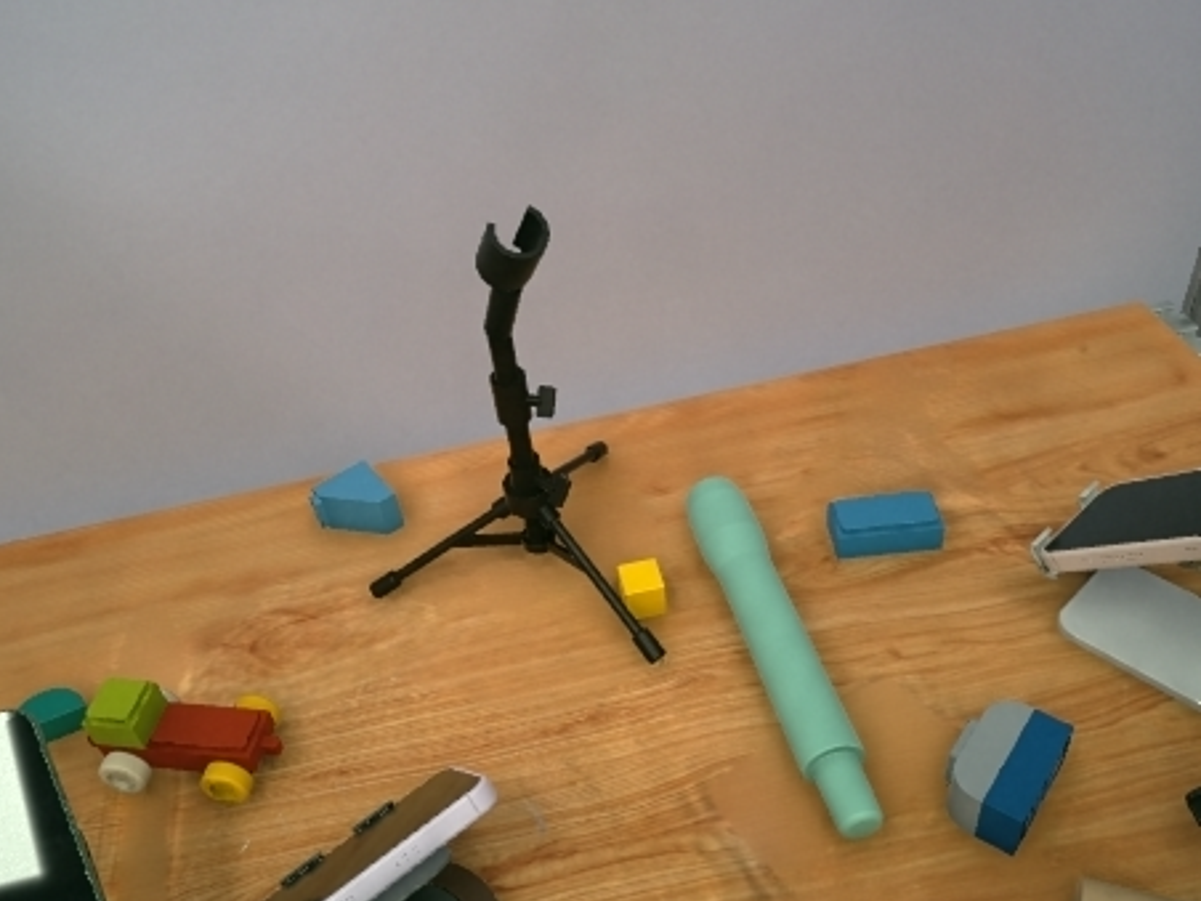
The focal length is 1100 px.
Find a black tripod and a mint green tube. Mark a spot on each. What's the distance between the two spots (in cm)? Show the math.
Black tripod: at (524, 482), depth ≈ 65.6 cm
Mint green tube: at (814, 713), depth ≈ 56.5 cm
Gap in the image plane ≈ 19.0 cm
Depth gap = 65.6 − 56.5 = 9.1 cm
Total distance = √(gap in the image plane² + depth gap²) = √(19.0² + 9.1²) = 21.1 cm
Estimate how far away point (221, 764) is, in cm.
60.4
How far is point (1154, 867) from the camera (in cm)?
51.6
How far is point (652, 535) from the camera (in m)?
0.723
